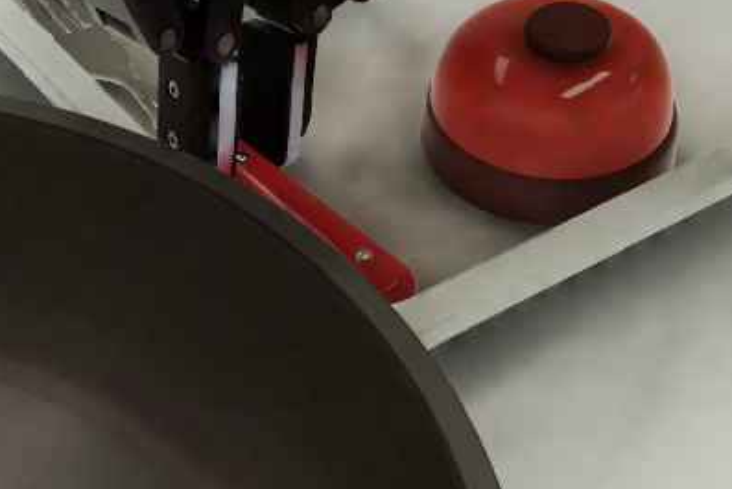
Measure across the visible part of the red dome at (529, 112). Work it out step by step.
Actual span ≈ 7.0 cm
Opposite edges: (426, 163), (661, 48)
Span in pixels = √((661 − 426)² + (163 − 48)²) = 262 px
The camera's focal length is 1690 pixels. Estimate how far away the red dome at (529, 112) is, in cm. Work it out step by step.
Depth = focal length × actual span / span in pixels = 1690 × 7.0 / 262 = 45.2 cm
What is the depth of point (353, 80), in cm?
50.2
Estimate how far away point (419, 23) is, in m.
0.522
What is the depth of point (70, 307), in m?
0.419
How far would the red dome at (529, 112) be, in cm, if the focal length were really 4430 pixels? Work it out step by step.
Depth = focal length × actual span / span in pixels = 4430 × 7.0 / 262 = 118.4 cm
